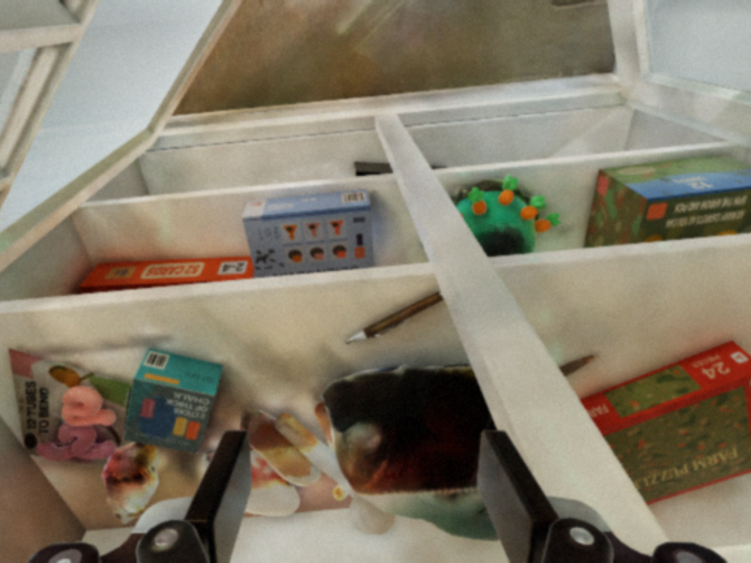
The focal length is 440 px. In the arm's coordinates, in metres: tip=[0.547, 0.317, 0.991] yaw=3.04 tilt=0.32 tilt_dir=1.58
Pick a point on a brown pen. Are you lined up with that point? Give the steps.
Brown pen: at (427, 304)
Going straight down, the gripper lands at: (329, 66)
Offset right in the picture ≈ 0.089 m
Offset up in the picture ≈ -0.140 m
Picture right, in the arm's axes = (cos(yaw), sin(yaw)) = (cos(3.04), sin(3.04)) = (-0.995, 0.101)
Picture up, in the arm's axes = (-sin(yaw), cos(yaw)) = (-0.101, -0.995)
Move = offset right × picture right + offset up × picture up = 0.089 × (-0.995, 0.101) + (-0.140) × (-0.101, -0.995) = (-0.074, 0.148) m
Target = tip + move = (0.547, 0.317) + (-0.074, 0.148) = (0.473, 0.465) m
Distance to move = √((-0.074)² + 0.148²) = 0.165 m
Lined up (within 0.02 m)? 0.165 ≥ 0.02, so no
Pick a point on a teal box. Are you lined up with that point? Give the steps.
Teal box: at (184, 392)
Going straight down, the gripper lands at: (329, 66)
Offset right in the picture ≈ -0.164 m
Offset up in the picture ≈ -0.220 m
Picture right, in the arm's axes = (cos(yaw), sin(yaw)) = (cos(3.04), sin(3.04)) = (-0.995, 0.101)
Picture up, in the arm's axes = (-sin(yaw), cos(yaw)) = (-0.101, -0.995)
Move = offset right × picture right + offset up × picture up = -0.164 × (-0.995, 0.101) + (-0.220) × (-0.101, -0.995) = (0.185, 0.202) m
Target = tip + move = (0.547, 0.317) + (0.185, 0.202) = (0.732, 0.519) m
Distance to move = √(0.185² + 0.202²) = 0.274 m
Lined up (within 0.02 m)? 0.274 ≥ 0.02, so no
